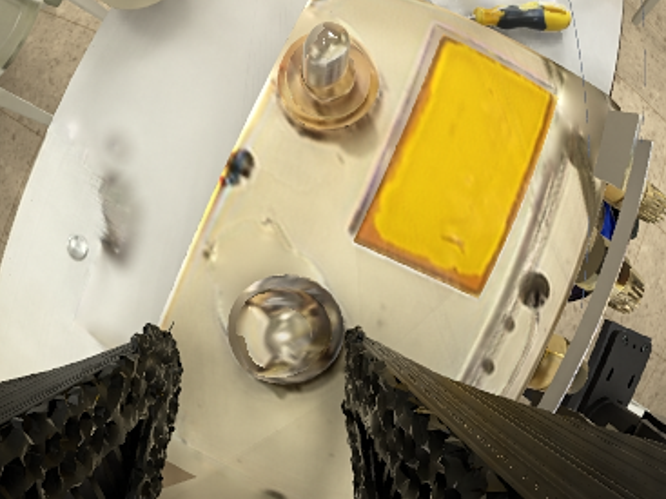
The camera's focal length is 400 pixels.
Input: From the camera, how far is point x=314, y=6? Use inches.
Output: approximately 3.6 in
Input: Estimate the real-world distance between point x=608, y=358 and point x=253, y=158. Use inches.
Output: approximately 15.8 in
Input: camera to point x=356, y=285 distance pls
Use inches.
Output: approximately 3.8 in
